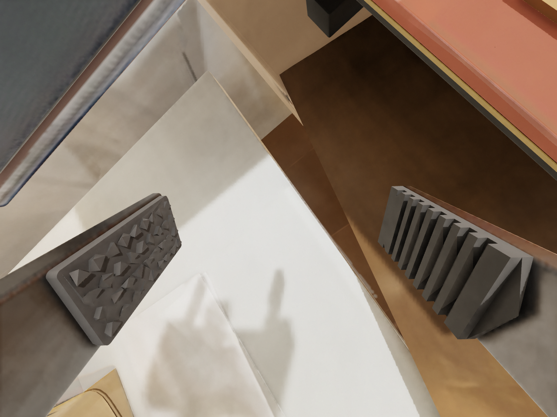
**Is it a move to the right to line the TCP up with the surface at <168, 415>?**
No.

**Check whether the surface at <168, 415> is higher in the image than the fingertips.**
No.

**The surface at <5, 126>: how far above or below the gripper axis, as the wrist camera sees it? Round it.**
A correction of 3 centimetres up.

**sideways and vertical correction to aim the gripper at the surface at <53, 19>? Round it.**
Correction is 8 centimetres to the left and 6 centimetres up.

